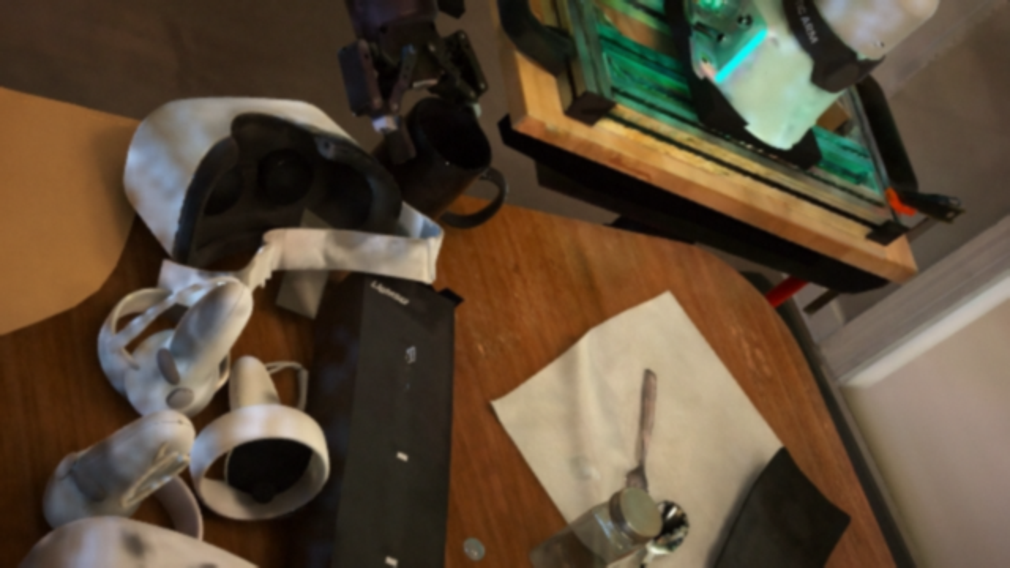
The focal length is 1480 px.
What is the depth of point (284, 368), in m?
1.114
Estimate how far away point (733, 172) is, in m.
1.610
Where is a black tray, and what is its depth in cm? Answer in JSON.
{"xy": [761, 538], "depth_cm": 134.8}
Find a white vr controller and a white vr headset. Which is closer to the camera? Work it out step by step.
White vr controller: at (198, 354), depth ≈ 96.1 cm
White vr headset: at (299, 210), depth ≈ 118.7 cm
Comparison: 96.1 < 118.7
Answer: white vr controller
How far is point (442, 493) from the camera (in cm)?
104.6
